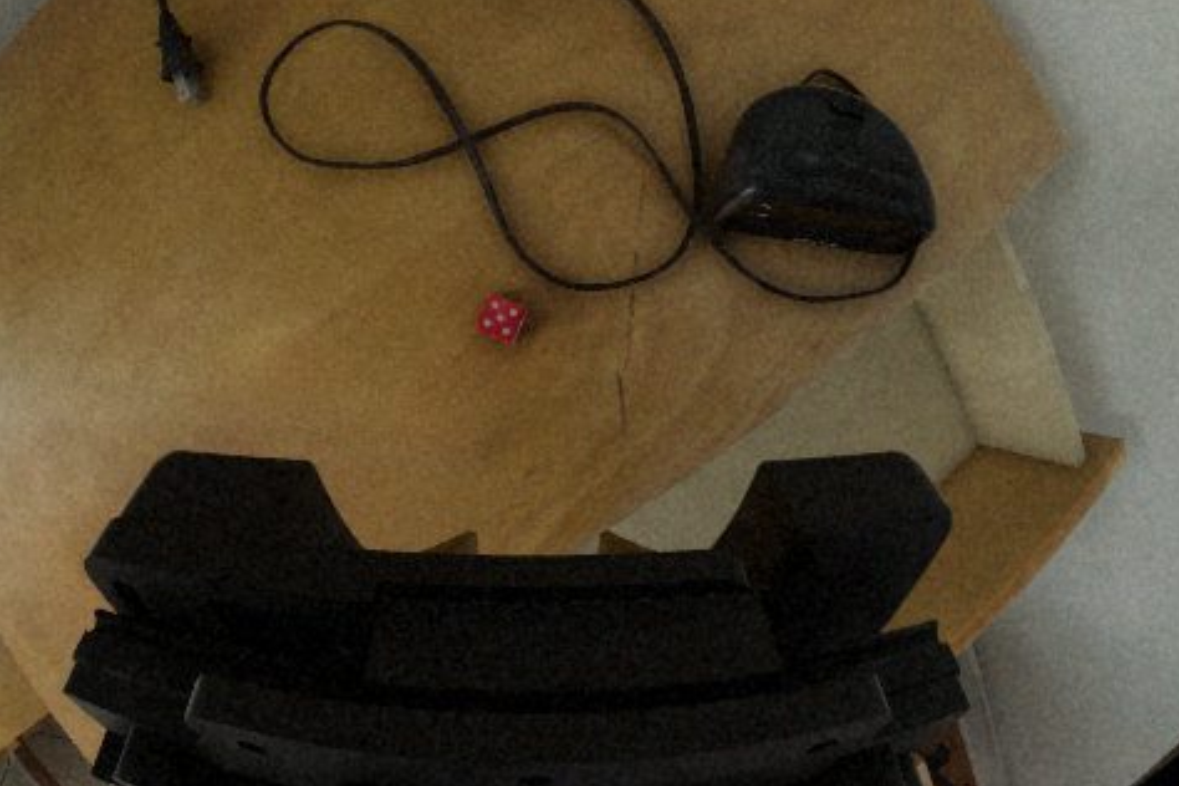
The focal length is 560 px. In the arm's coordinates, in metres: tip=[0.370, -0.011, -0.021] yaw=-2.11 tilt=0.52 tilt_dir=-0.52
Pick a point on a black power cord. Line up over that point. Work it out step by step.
Black power cord: at (177, 60)
Where the gripper would land: (540, 483)
Gap right in the image: about -0.175 m
Gap up in the image: about 0.193 m
Image right, in the arm's axes = (cos(yaw), sin(yaw)) = (cos(-2.11), sin(-2.11)) = (-0.513, -0.858)
Image up, in the arm's axes = (-sin(yaw), cos(yaw)) = (0.858, -0.513)
Move = gap right * image right + gap up * image up = -0.175 * (-0.513, -0.858) + 0.193 * (0.858, -0.513) = (0.255, 0.051) m
Goal = tip + move = (0.370, -0.011) + (0.255, 0.051) = (0.625, 0.040) m
Length of the move = sqrt(0.255^2 + 0.051^2) = 0.260 m
Already lined up (within 0.02 m)? 0.260 >= 0.02, so no
